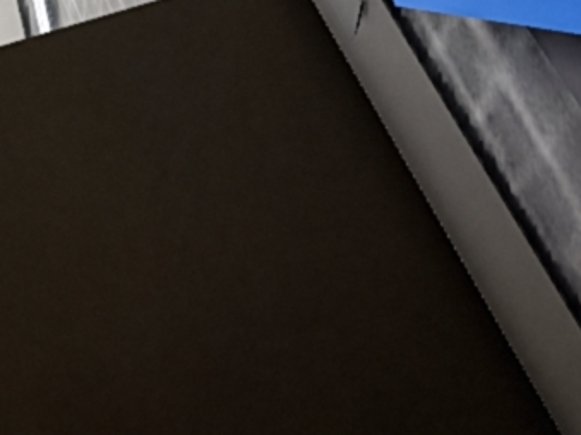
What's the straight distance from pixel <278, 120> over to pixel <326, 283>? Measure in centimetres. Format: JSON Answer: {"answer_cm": 2.3}
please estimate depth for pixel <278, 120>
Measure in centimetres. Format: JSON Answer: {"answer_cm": 18.1}
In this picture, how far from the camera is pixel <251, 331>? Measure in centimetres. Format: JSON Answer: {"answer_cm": 16.5}
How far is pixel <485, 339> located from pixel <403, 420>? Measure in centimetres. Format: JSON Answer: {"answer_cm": 1.4}
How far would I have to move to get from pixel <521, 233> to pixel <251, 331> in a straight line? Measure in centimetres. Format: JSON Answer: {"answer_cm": 3.2}
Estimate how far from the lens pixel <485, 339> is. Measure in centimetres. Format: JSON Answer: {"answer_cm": 16.8}
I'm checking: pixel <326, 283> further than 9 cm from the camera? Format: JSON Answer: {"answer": true}
